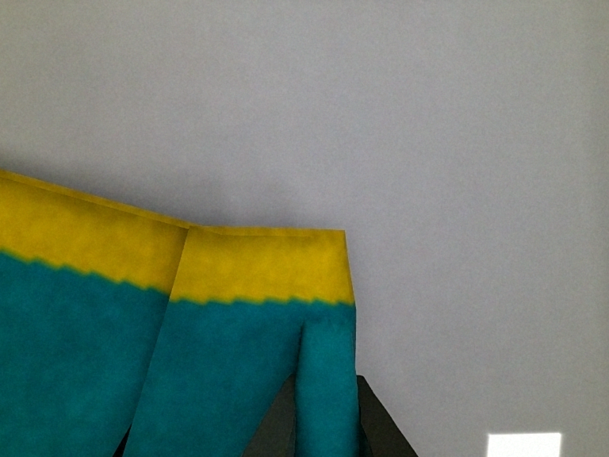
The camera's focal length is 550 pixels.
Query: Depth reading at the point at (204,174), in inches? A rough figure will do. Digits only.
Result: 5
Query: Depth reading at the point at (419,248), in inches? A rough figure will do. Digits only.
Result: 6
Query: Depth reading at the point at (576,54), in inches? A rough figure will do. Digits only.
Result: 7
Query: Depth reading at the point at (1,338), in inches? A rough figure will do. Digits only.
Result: 4
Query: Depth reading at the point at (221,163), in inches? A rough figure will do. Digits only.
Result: 5
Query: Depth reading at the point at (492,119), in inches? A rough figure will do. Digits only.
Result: 6
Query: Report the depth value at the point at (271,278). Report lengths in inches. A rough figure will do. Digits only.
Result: 4
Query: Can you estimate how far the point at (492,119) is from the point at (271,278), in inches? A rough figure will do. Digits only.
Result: 3
